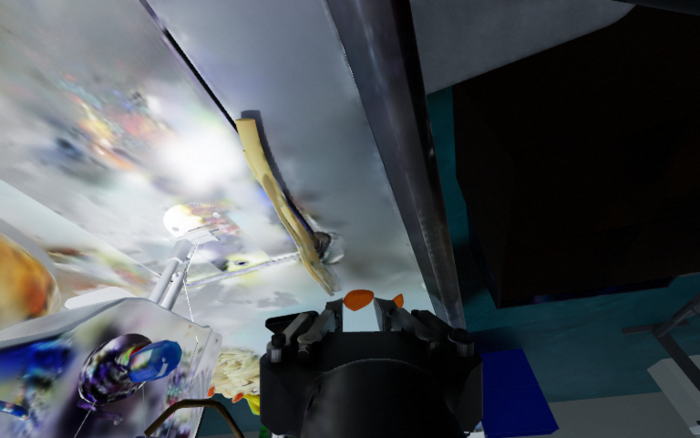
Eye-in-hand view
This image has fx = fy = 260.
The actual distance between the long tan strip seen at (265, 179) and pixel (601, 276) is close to 80 cm.
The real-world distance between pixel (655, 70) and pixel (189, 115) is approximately 75 cm.
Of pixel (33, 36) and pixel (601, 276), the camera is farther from pixel (601, 276).
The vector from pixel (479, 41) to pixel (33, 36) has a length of 61 cm.
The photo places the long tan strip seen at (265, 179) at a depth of 19 cm.
